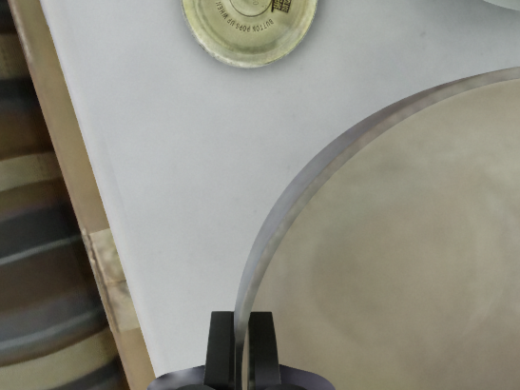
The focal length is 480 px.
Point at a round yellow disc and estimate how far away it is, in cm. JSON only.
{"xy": [266, 21], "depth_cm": 22.8}
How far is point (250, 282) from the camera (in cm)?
11.2
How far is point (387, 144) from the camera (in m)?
0.166
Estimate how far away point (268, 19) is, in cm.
22.8
